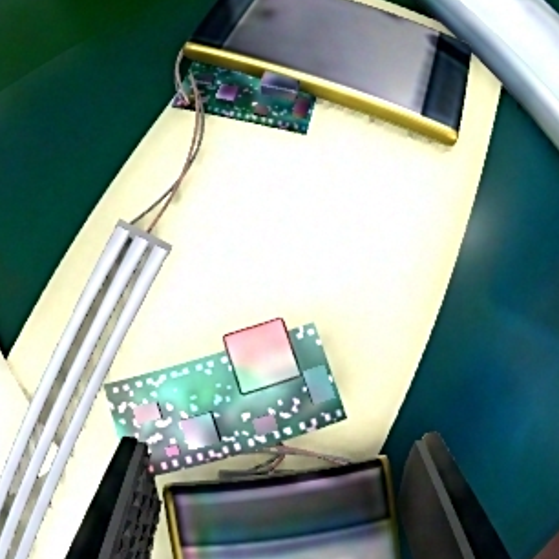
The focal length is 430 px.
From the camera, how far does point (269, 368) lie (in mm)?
90

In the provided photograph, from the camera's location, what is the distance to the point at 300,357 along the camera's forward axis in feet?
0.317

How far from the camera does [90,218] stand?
0.444 ft

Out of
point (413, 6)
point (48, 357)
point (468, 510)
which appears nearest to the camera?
point (468, 510)

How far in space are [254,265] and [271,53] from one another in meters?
0.081

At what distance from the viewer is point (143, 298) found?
0.128 meters

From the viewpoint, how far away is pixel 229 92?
0.143 m

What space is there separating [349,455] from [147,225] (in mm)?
98

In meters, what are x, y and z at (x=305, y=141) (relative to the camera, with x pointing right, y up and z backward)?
(0.010, 0.049, -0.146)

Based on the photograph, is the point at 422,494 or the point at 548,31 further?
the point at 548,31

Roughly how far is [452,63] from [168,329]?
14.8 cm

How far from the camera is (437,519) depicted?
7.3 centimetres

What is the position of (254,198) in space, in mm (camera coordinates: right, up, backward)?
(-8, 27, -140)

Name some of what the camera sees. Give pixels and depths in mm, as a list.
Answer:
- white pack (505, 13): 152 mm

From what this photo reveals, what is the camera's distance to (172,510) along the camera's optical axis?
0.092 meters

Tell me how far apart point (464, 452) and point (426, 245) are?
71 millimetres

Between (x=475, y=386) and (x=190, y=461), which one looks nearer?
(x=190, y=461)

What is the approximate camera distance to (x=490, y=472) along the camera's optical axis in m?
0.122
